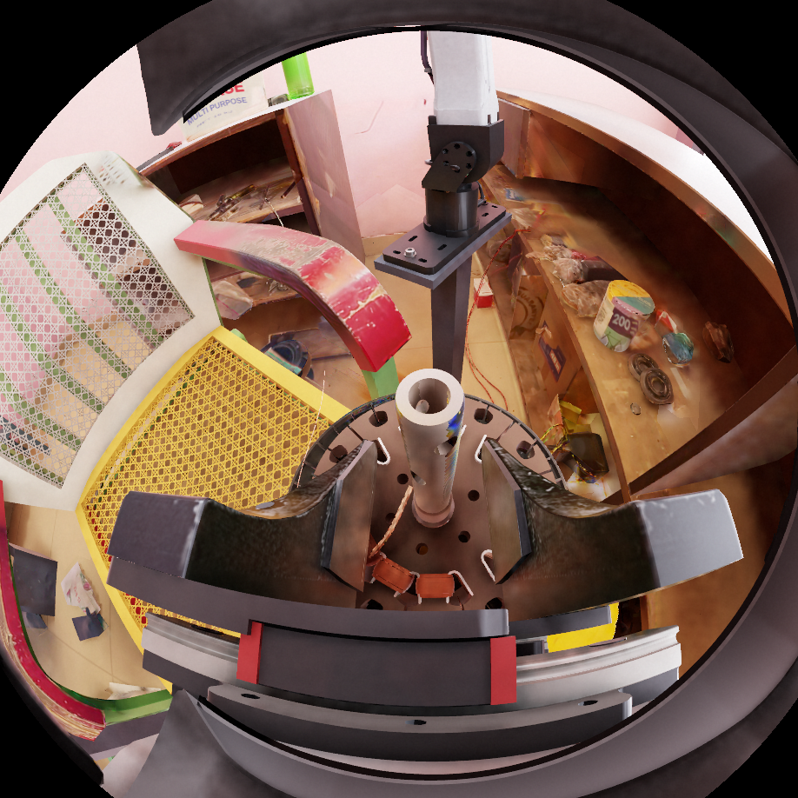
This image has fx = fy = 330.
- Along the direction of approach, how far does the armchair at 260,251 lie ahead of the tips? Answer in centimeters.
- Approx. 17.8 centimetres.
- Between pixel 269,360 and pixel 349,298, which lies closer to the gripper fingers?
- Pixel 349,298 is the nearer one.
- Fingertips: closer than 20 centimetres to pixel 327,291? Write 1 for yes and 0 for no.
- 1
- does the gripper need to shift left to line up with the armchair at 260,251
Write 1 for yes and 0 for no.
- 1
